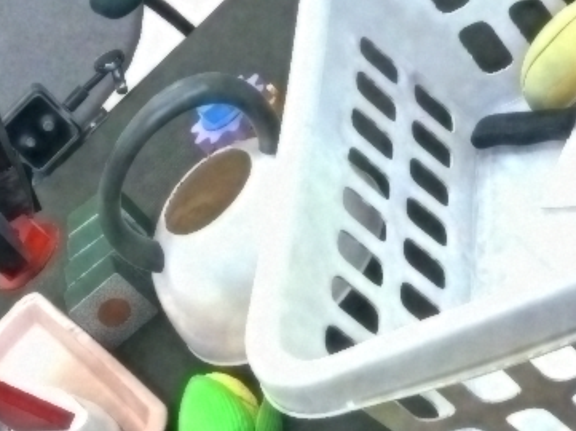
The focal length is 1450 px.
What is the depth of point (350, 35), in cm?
65.2
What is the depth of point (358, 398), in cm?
47.8
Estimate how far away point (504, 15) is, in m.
0.664
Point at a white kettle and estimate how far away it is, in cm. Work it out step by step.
Pixel: (185, 248)
Edge pixels: (170, 322), (199, 73)
Size in pixels = √((199 - 170)² + (322 - 73)²) = 251 px
Actual size ≈ 12.4 cm
Distance = focal length × actual size / size in pixels = 1450 × 12.4 / 251 = 71.6 cm
